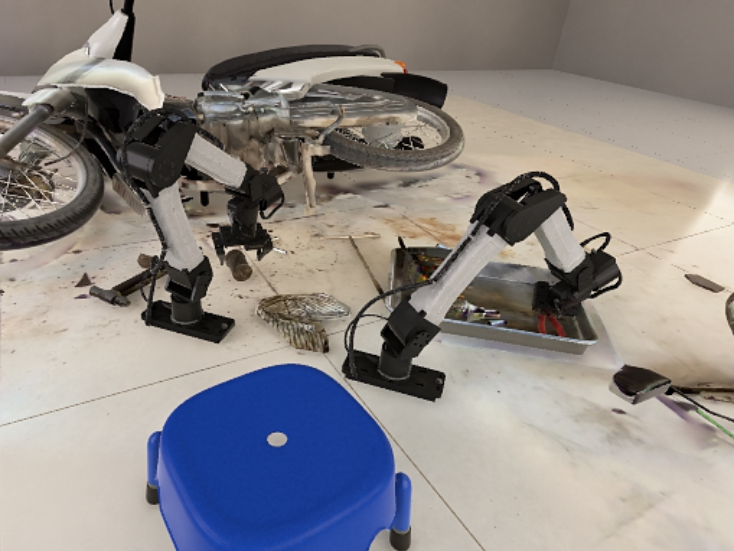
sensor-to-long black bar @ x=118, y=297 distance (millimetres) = 1093
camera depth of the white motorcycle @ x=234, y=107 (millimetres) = 1393
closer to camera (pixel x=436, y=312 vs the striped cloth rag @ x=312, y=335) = pixel x=436, y=312
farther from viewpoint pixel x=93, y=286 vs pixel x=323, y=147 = pixel x=323, y=147
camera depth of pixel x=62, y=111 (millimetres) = 1423
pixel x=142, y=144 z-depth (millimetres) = 833
